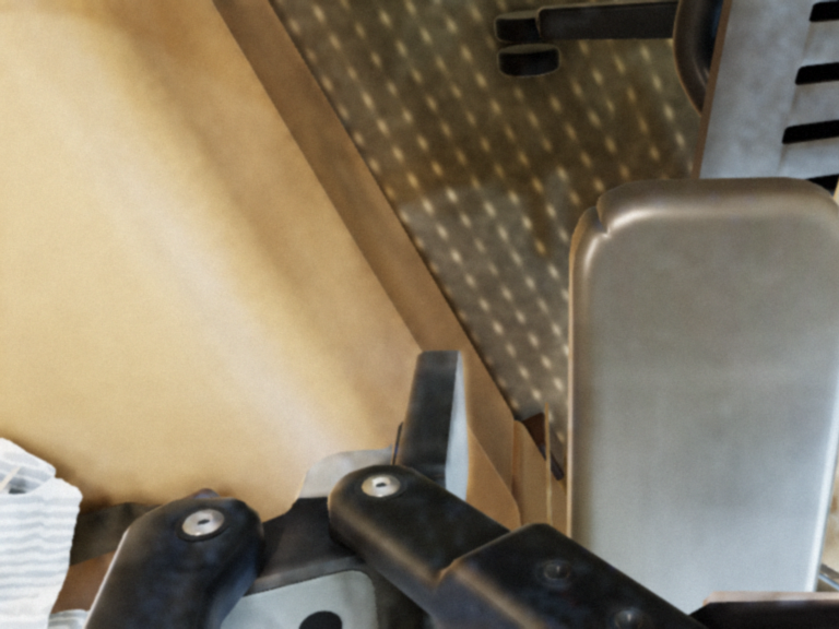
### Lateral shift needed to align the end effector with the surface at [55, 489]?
left 0.252 m

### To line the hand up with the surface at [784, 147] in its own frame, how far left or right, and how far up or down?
right 0.078 m; down 0.026 m

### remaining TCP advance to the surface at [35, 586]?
0.233 m

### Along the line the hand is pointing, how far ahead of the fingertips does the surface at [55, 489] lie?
0.248 m

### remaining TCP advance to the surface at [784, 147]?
0.265 m

